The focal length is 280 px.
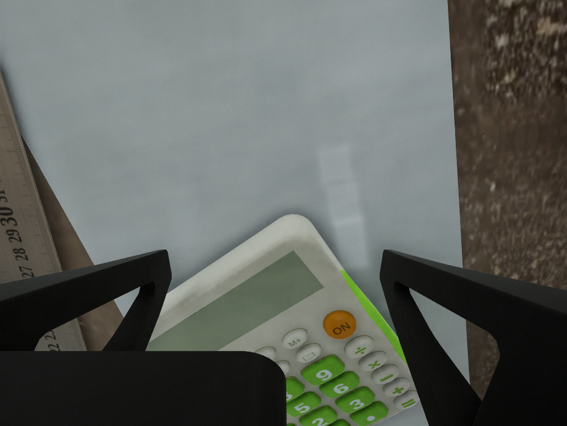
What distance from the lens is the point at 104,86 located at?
0.382ft

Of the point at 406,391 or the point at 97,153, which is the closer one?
the point at 97,153

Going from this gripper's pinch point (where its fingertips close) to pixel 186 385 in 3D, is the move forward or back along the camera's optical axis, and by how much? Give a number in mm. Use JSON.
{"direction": "back", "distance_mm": 86}

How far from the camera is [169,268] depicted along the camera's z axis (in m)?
0.117

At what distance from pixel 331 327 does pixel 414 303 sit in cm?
4.3

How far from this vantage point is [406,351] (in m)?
0.095

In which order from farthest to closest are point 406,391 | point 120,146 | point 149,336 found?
point 406,391
point 120,146
point 149,336

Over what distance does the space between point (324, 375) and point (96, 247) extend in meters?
0.132

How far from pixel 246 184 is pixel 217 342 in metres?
0.075

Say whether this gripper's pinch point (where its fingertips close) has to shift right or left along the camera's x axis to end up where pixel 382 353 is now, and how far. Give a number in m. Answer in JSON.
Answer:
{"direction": "right", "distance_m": 0.054}

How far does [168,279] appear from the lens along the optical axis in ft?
0.381

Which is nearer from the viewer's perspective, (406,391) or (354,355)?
(354,355)

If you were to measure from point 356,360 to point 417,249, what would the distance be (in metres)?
0.065

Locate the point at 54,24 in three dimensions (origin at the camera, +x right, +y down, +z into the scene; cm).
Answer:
(-9.0, -7.4, 10.9)

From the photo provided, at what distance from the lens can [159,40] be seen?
111mm

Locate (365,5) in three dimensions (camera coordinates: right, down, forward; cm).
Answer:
(3.2, -8.0, 10.8)

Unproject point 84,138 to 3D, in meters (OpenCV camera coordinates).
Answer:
(-0.088, -0.033, 0.123)

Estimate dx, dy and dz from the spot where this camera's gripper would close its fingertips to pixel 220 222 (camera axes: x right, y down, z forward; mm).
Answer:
(-28, -17, 19)

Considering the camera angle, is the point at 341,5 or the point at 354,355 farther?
the point at 354,355

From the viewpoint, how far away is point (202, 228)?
0.453 ft

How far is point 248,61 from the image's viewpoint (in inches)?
4.48

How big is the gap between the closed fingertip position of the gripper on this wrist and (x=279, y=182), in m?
0.038

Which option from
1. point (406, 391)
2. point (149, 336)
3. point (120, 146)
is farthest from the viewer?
point (406, 391)

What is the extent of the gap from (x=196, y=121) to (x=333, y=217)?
77 mm

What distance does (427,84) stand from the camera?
0.386ft

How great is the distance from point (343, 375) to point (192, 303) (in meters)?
0.089

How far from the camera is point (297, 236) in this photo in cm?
11.1
